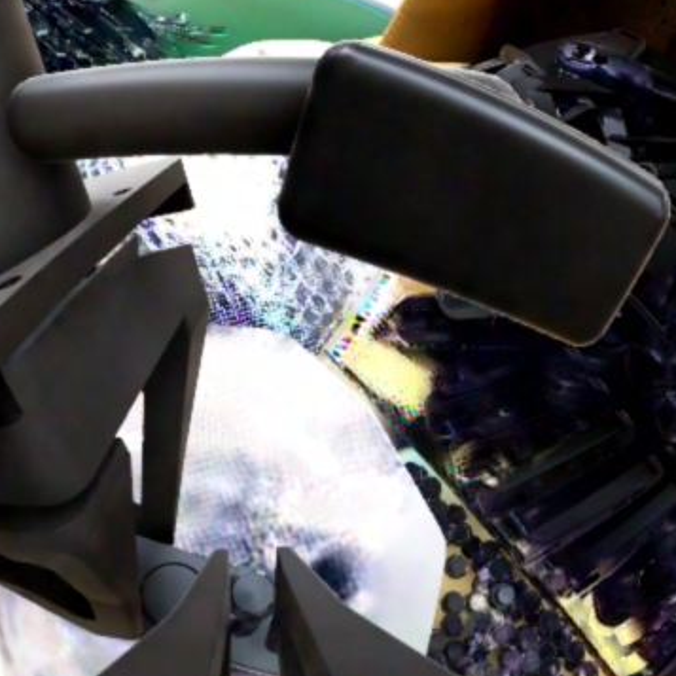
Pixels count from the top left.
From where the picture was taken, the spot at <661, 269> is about 25.7 cm away.
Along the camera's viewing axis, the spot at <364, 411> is 23.0 cm out.
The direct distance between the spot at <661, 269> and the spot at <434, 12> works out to 24.9 cm.
